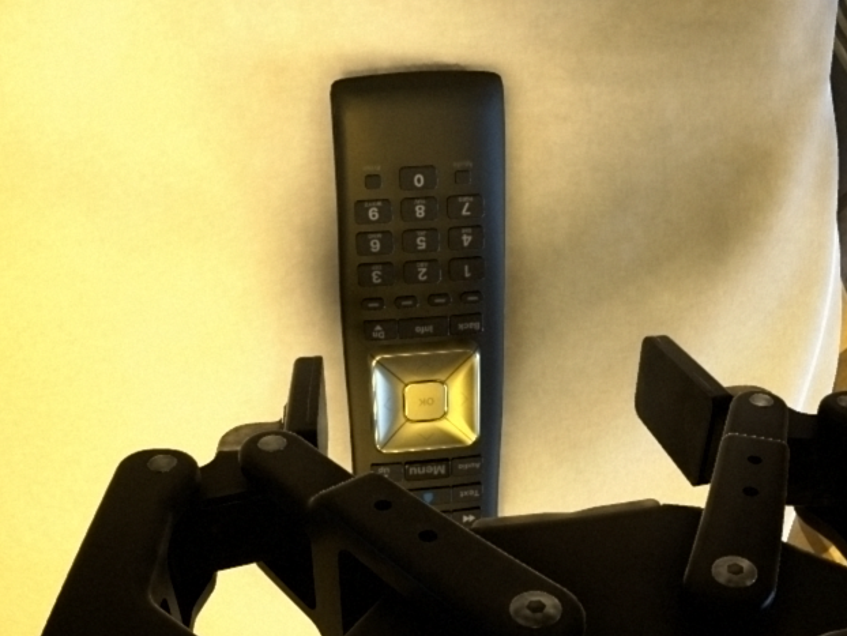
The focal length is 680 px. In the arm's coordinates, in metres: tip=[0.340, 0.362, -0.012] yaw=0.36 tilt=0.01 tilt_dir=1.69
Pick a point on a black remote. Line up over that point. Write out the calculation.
Black remote: pixel (425, 380)
Where the gripper would land: (461, 324)
Error right in the picture ≈ -0.011 m
Error up in the picture ≈ -0.018 m
Picture right, in the arm's axes = (cos(yaw), sin(yaw)) = (cos(0.36), sin(0.36)) = (0.936, 0.352)
Picture up, in the arm's axes = (-sin(yaw), cos(yaw)) = (-0.352, 0.936)
Move = error right × picture right + error up × picture up = -0.011 × (0.936, 0.352) + (-0.018) × (-0.352, 0.936) = (-0.004, -0.021) m
Target = tip + move = (0.340, 0.362) + (-0.004, -0.021) = (0.336, 0.341) m
Length of the move = √((-0.004)² + (-0.021)²) = 0.021 m
Lined up to begin with (within 0.02 m)? 0.021 ≥ 0.02, so no
